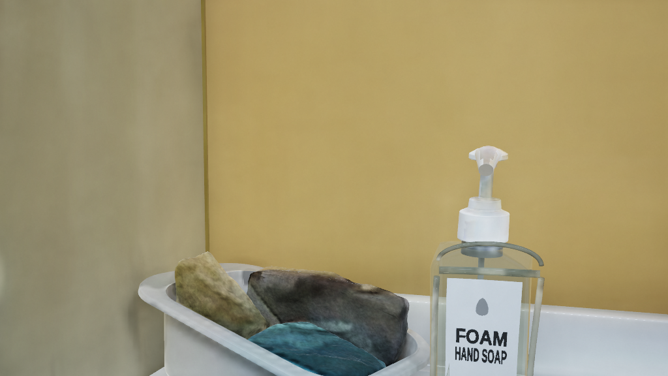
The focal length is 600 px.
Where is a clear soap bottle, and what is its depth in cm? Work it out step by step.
Location: (483, 277)
Opposite edges: (430, 308), (540, 308)
Apparent size = 540 - 430 = 110 px
Physical size: about 7.0 cm
Depth = focal length * physical size / apparent size = 600 * 7.0 / 110 = 38.2 cm
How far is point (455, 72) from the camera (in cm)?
52.7
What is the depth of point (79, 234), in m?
0.44
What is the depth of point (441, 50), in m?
0.53
